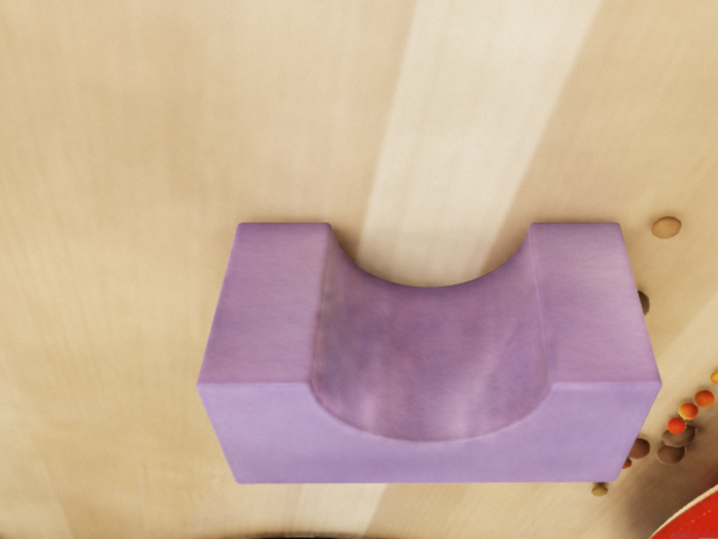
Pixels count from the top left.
1. What distance separates the purple block at (433, 378) from the point at (282, 443), in mm? Just the number.
31
2. What distance is the purple block at (433, 378) from the camera at, in mm? Just the number.
137
3. Need the farther of the point at (55, 38) and the point at (194, 210) from the camera.
point at (194, 210)
4. I'd like the distance from the camera to the point at (616, 380). In mm, please. Just the number.
111
5. What's the depth of the point at (282, 443) in this frame, in mm? Just the number.
129
6. What's the 3D distance the point at (194, 210) to the point at (616, 380), in mm? Just the number.
84
7. Tell me how far into the scene the point at (377, 478) sits, measured from the camera. In mm, please. Just the number.
139
